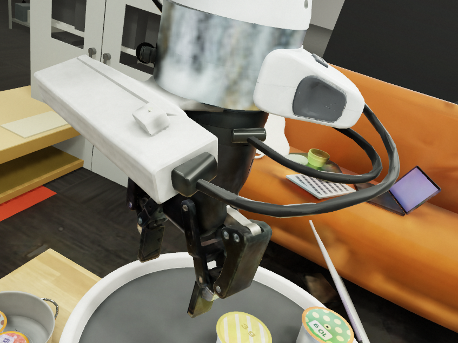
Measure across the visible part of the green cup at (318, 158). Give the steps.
True span ≈ 10.0 cm
Opposite edges: (308, 153), (327, 162)
Span in the image = √((327 - 308)² + (162 - 153)²) = 21 px
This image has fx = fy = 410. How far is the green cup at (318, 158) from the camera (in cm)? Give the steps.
Distance from the camera = focal length × true span / span in the image = 410 × 10.0 / 21 = 195.2 cm
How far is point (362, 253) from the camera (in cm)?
173.5
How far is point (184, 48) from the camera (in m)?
0.227
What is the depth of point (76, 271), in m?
0.720
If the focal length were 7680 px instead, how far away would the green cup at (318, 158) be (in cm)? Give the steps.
Distance from the camera = focal length × true span / span in the image = 7680 × 10.0 / 21 = 3657.1 cm
